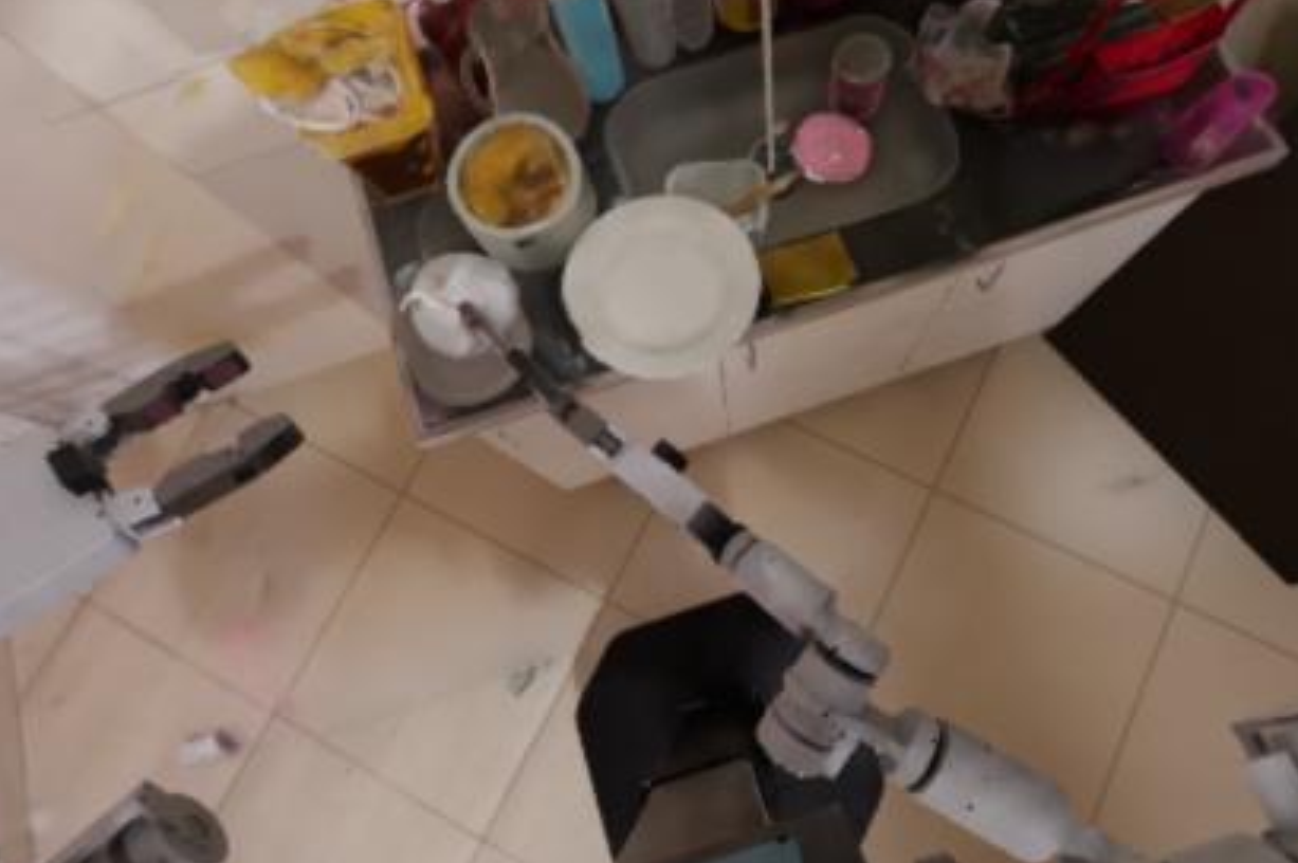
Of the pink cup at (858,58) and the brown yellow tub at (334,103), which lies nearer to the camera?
brown yellow tub
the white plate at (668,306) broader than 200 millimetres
yes
